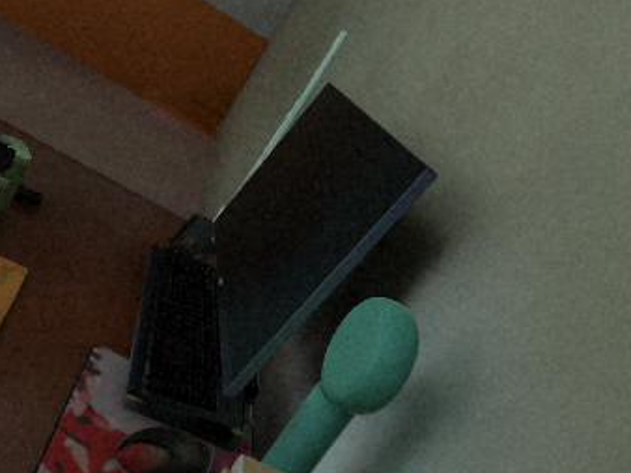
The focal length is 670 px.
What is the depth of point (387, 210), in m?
0.649
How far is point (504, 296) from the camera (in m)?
0.596
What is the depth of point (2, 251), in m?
0.890
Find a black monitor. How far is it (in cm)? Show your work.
Position in the image: (273, 240)
Edge pixels: (220, 329), (383, 127)
Span in pixels = √((383 - 220)² + (329 - 127)²) = 260 px
Real span ≈ 31.7 cm
Distance from the camera = focal length · real span / span in pixels = 670 · 31.7 / 260 = 81.7 cm
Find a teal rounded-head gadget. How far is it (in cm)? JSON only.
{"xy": [372, 369], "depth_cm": 50.9}
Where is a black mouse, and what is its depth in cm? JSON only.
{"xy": [152, 457], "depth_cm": 65.3}
